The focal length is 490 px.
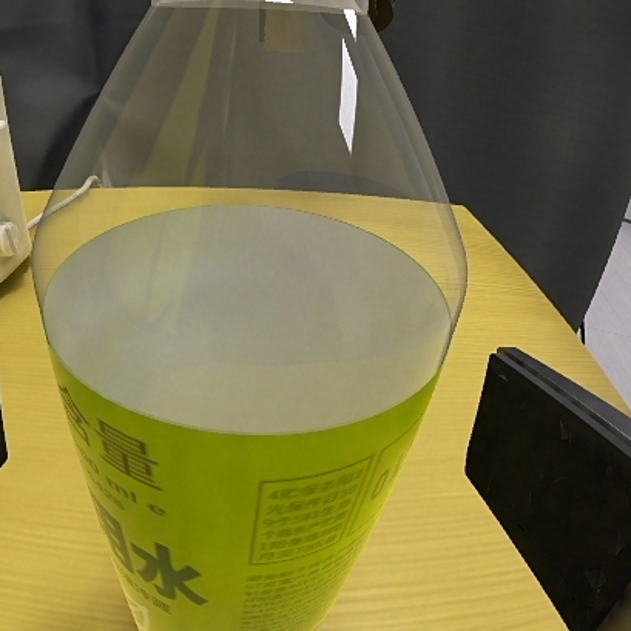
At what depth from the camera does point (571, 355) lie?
0.344 m

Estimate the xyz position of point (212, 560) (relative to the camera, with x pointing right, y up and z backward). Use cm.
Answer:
(-1.4, -3.6, -6.4)

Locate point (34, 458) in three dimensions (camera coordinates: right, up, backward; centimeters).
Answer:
(-13.5, -7.0, -20.2)

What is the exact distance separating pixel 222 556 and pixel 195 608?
0.025 m

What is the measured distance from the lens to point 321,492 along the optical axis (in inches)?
2.29

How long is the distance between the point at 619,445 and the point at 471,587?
17.2 cm

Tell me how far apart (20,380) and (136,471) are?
0.241 meters

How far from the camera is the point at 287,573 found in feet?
0.229

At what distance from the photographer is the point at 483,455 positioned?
0.080 m

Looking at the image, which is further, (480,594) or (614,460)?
(480,594)

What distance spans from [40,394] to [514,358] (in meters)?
0.248

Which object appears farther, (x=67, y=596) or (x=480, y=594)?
(x=480, y=594)

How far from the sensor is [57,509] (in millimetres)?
182

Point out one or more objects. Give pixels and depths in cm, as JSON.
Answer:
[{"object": "water bottle", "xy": [204, 361], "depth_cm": 4.3}]

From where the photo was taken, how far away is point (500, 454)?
0.074 m

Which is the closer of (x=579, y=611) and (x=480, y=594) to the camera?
(x=579, y=611)

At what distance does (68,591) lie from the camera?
0.499 feet

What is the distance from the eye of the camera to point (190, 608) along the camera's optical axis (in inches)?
3.02
